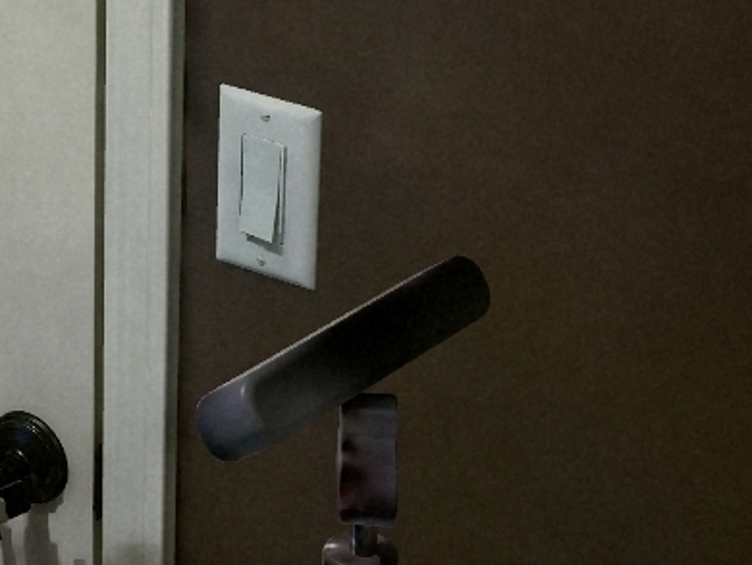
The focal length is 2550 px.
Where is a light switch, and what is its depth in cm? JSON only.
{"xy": [267, 216], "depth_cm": 157.3}
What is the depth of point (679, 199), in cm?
140.0
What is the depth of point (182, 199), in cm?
162.6
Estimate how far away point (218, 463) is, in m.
1.68
